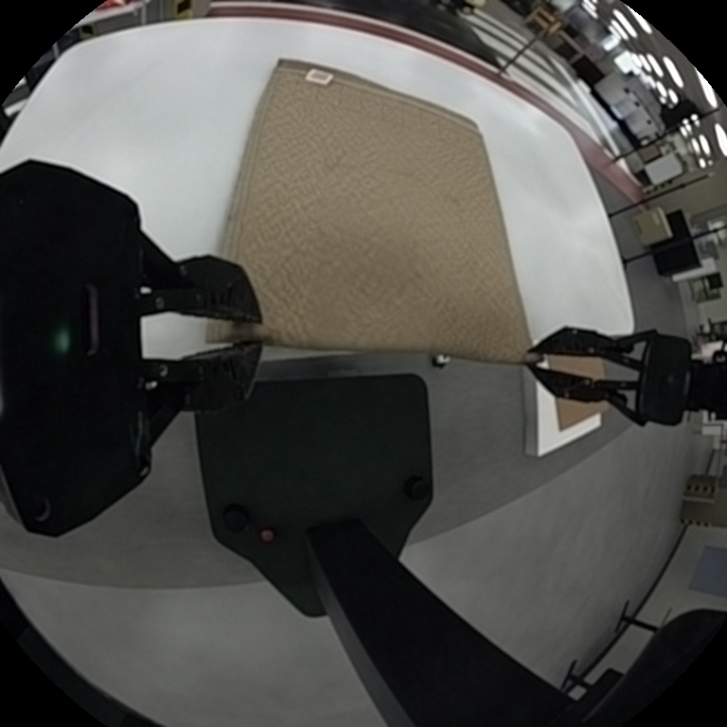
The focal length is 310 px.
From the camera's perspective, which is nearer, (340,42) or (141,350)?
(141,350)

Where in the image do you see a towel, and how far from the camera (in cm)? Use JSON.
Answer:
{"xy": [368, 245], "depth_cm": 25.5}

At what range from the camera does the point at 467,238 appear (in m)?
0.319

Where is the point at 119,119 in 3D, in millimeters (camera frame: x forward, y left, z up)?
(192, 284, 284)

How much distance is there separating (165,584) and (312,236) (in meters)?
1.269

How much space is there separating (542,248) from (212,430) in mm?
737

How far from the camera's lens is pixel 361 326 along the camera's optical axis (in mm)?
234

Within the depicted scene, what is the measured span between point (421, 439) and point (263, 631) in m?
1.042

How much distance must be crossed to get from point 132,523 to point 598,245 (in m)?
1.576

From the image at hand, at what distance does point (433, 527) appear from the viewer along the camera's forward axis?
1.156 metres

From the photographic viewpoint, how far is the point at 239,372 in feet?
0.495

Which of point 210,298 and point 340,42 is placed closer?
point 210,298

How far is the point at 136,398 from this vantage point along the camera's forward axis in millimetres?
66

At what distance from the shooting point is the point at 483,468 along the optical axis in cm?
127.3

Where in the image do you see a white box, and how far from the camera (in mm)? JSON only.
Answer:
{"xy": [539, 412], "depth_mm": 1309}

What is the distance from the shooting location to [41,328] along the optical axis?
37mm

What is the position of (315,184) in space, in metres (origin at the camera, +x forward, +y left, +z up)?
(0.260, 0.046, 0.174)

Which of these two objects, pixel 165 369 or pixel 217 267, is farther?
pixel 217 267

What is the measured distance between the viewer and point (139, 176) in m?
0.207
